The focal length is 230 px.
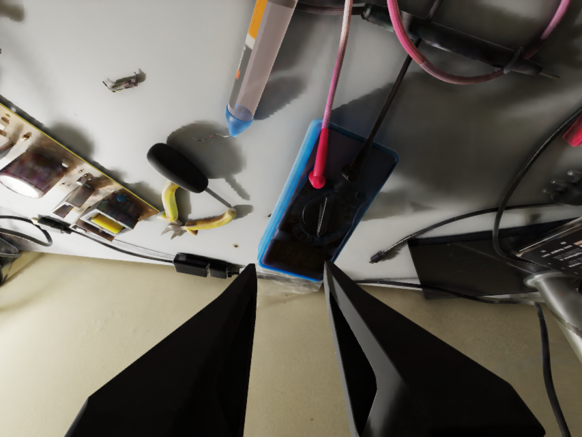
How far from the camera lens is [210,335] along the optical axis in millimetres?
57

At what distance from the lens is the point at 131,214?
0.259 metres

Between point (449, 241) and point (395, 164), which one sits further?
point (449, 241)

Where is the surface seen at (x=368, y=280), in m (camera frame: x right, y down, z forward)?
(0.121, 0.098, 0.361)

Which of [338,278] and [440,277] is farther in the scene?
[440,277]

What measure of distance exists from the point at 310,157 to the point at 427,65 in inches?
3.01

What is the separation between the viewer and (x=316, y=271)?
202 mm

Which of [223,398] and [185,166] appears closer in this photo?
[223,398]

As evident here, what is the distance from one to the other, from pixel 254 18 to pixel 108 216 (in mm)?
241

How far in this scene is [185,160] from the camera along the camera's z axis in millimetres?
192

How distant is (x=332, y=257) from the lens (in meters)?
0.197

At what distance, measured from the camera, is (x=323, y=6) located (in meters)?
0.116

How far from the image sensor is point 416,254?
280mm

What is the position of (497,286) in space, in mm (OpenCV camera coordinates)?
(286, 95, 326)

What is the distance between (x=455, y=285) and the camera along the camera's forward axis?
335mm

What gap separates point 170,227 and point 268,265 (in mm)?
161

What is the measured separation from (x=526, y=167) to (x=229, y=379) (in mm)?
242
